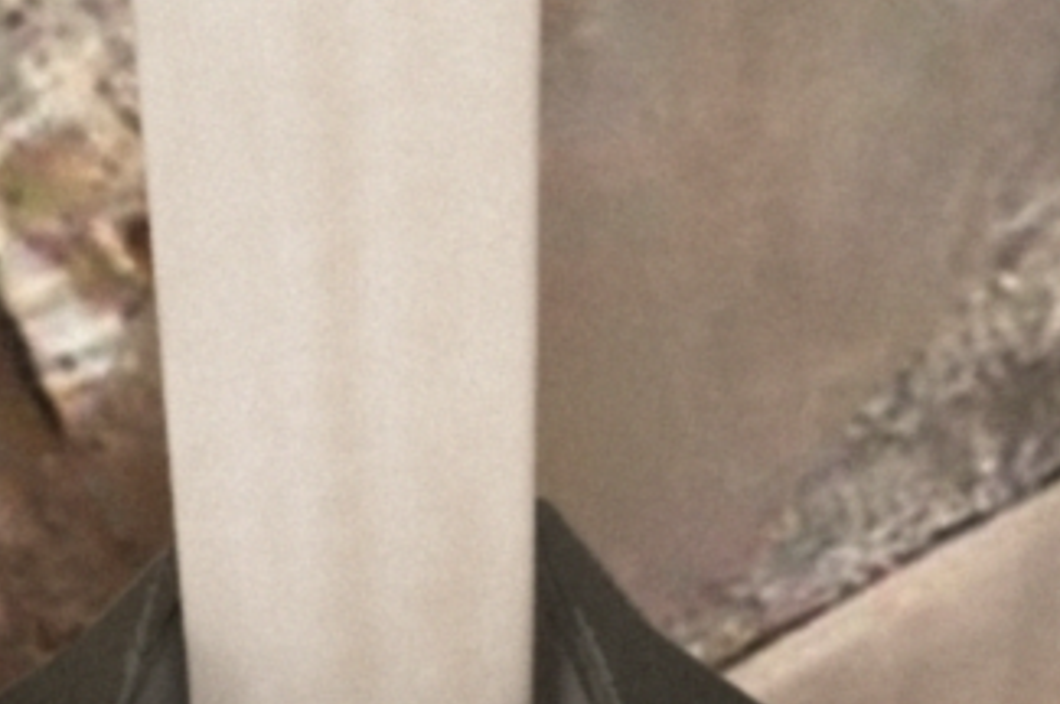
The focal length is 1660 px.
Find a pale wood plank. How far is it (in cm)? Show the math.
Pixel: (344, 174)
Edges: (172, 488), (534, 488)
Apparent span = 534 - 172 = 362 px
True span ~ 2.4 cm
Depth = focal length * true span / apparent span = 1660 * 2.4 / 362 = 11.0 cm
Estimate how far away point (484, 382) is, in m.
0.11
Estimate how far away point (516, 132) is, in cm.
10.0
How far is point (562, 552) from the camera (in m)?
0.13
